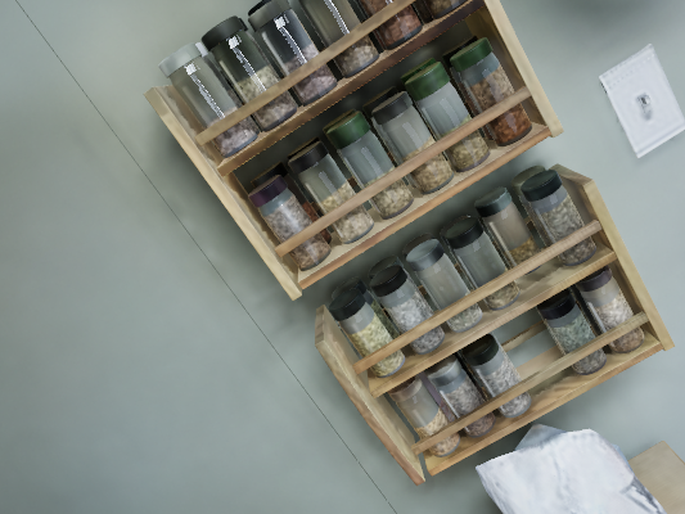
Along the optical axis, the spice rack jar seen at (424, 414) is offset behind the surface at (498, 85) by 11.4 centimeters.
Between the surface at (172, 491) and the surface at (296, 167), the greater distance from the camera belongs to the surface at (172, 491).
Checking the surface at (355, 237) against the surface at (650, 204), the one with less depth is the surface at (355, 237).
The camera sees the surface at (252, 429) at a depth of 79.8 centimeters.
From where the picture was taken, the surface at (643, 231) is about 75.4 centimeters away.
As the crow flies, the spice rack jar seen at (424, 414) to the surface at (643, 231) is 35.4 centimeters.
